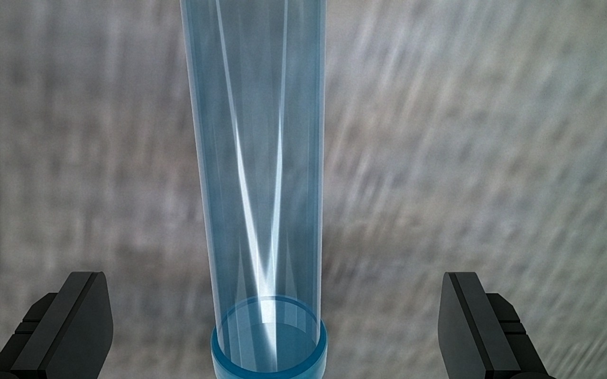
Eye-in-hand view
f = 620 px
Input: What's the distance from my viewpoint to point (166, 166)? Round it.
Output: I'd say 16 cm.
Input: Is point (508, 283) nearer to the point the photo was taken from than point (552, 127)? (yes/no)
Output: no
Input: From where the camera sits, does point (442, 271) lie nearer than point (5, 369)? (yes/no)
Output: no
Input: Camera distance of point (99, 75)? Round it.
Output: The camera is 14 cm from point (99, 75).
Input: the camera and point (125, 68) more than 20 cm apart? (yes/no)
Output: no
